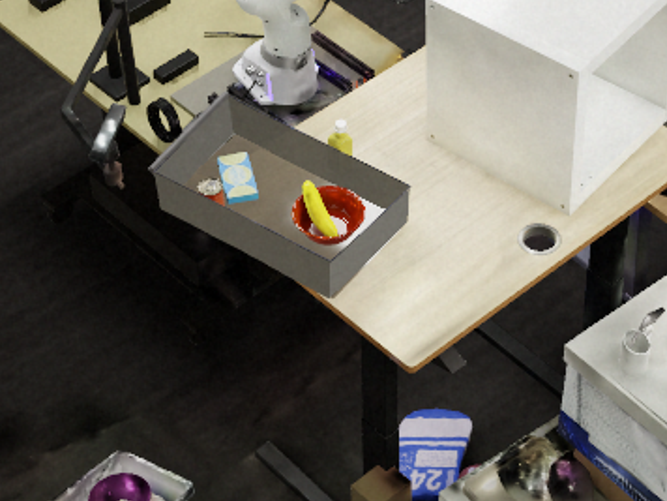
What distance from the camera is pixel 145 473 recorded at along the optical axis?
516.2cm

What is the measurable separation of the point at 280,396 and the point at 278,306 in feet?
1.053

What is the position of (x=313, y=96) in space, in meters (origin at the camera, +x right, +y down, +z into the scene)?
(-0.049, -0.379, 5.075)

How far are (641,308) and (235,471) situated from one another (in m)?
1.394

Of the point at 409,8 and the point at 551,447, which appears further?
the point at 409,8

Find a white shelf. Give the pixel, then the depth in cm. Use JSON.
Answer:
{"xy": [559, 38], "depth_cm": 423.8}

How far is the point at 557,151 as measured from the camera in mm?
4358

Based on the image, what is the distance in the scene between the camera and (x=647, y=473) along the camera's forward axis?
4.291 meters

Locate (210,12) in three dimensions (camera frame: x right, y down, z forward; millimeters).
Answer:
(-318, -616, 5325)

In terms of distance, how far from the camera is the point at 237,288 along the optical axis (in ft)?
18.329

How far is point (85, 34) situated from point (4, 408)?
1019 mm

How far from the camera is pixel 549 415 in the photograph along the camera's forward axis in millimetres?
5398

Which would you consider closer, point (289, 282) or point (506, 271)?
point (506, 271)

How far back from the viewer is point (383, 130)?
466.6 centimetres

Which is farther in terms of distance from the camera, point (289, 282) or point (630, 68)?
point (289, 282)

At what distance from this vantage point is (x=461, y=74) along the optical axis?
14.488ft

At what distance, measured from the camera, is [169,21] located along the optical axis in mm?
5300

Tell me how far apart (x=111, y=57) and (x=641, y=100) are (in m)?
1.320

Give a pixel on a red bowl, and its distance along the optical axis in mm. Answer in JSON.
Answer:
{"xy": [349, 218], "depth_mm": 4465}

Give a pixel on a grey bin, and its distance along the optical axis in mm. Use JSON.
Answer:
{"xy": [253, 229], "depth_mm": 4336}
